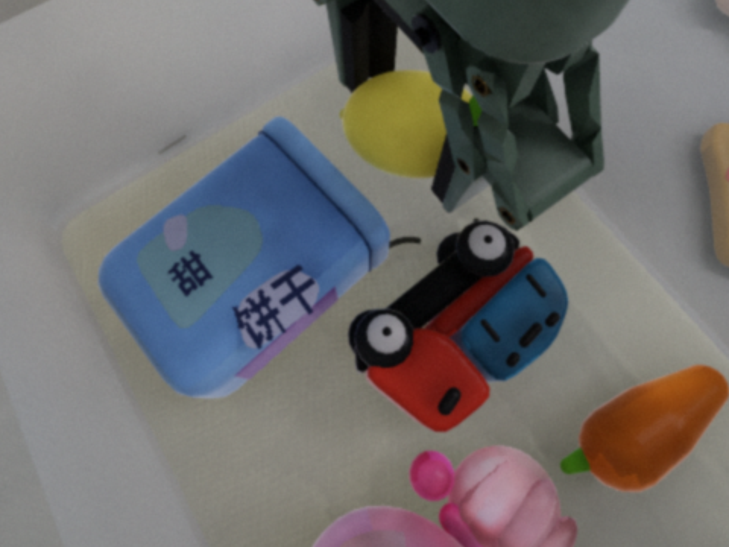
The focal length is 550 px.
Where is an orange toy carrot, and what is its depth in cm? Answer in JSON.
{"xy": [634, 462], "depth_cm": 20.2}
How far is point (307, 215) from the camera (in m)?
0.213
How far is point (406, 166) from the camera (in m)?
0.216
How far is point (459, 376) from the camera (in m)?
0.207
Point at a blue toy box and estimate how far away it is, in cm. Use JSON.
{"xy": [316, 240], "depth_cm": 20.9}
